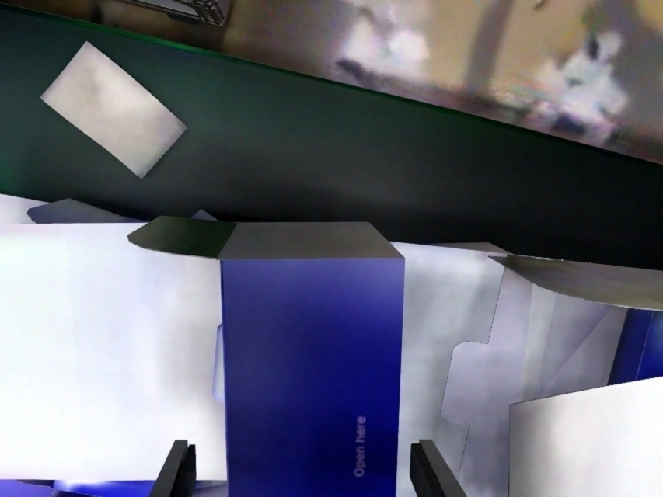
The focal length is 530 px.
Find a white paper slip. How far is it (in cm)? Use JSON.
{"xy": [129, 125], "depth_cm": 29.2}
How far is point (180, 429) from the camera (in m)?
0.248
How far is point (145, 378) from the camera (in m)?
0.243
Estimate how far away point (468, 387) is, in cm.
24.4
